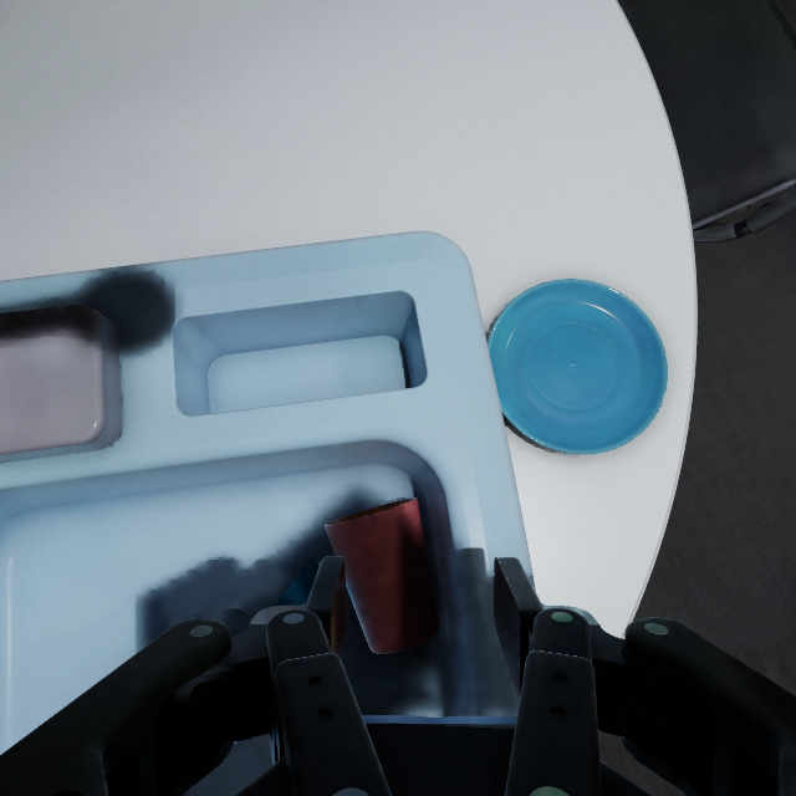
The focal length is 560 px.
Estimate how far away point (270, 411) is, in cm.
20.7
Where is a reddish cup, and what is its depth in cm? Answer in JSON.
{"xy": [402, 597], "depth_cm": 21.8}
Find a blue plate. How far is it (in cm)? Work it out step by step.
Location: (588, 391)
Opposite edges: (561, 278), (599, 453)
Span in pixels = sqrt((599 - 561)^2 + (453 - 278)^2) = 179 px
Actual span ≈ 9.9 cm
Depth = focal length * actual span / span in pixels = 560 * 9.9 / 179 = 31.0 cm
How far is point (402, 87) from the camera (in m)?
0.351
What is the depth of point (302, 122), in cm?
34.5
